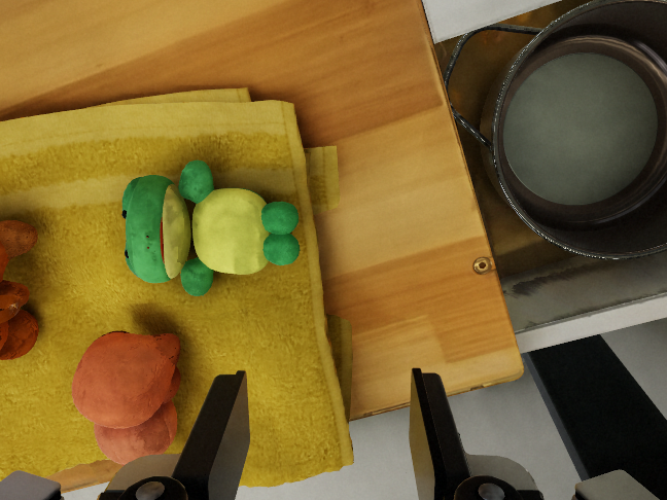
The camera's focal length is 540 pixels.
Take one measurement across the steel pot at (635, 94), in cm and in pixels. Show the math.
Physical size: about 12.2 cm
Edges: (580, 5), (633, 259)
Apparent size = sqrt((633 - 580)^2 + (259 - 5)^2) = 259 px
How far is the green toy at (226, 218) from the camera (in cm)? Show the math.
Physical size: about 6.5 cm
Edges: (124, 250), (285, 201)
Apparent size = sqrt((285 - 124)^2 + (250 - 201)^2) = 168 px
Depth = focal length * physical size / apparent size = 540 * 6.5 / 168 = 20.9 cm
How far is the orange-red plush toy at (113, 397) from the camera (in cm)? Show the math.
Physical size: about 4.0 cm
Edges: (71, 395), (171, 401)
Apparent size = sqrt((171 - 71)^2 + (401 - 395)^2) = 100 px
Depth = focal length * physical size / apparent size = 540 * 4.0 / 100 = 21.6 cm
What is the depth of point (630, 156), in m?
0.31
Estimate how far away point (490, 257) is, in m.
0.25
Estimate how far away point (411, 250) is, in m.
0.25
